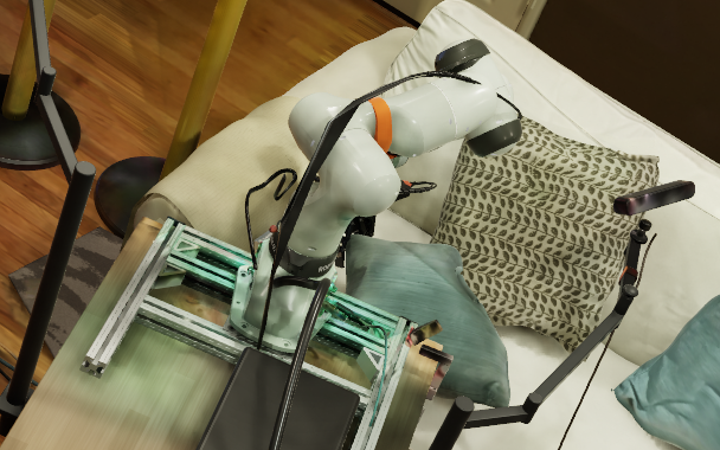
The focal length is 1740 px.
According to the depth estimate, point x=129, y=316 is 3.0 metres from the camera.
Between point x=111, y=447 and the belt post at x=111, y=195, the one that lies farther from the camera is the belt post at x=111, y=195.
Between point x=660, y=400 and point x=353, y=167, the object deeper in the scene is point x=660, y=400.
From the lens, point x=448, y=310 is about 3.4 metres away.
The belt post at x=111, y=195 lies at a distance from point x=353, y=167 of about 1.6 metres.
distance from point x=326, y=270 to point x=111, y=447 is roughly 0.5 metres
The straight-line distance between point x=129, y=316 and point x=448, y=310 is 0.7 metres.
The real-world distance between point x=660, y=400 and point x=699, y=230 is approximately 0.4 metres.
